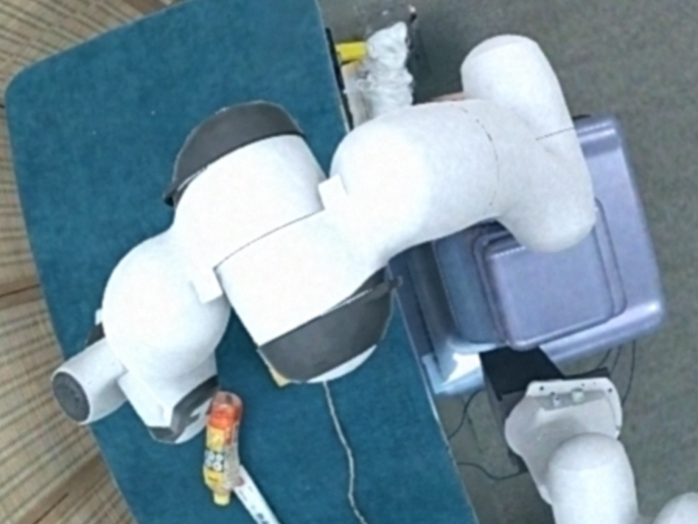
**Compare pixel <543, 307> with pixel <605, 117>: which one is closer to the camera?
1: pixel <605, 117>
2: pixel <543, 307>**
2: pixel <543, 307>

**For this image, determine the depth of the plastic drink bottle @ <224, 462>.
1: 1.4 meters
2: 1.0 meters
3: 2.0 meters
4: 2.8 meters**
2: 1.0 meters

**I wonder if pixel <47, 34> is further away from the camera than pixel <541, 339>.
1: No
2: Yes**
2: Yes

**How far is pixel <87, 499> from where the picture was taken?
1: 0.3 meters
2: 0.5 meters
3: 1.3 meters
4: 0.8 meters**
3: 1.3 meters

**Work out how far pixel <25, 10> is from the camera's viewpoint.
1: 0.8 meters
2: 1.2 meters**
2: 1.2 meters

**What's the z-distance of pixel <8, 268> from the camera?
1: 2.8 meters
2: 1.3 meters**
2: 1.3 meters

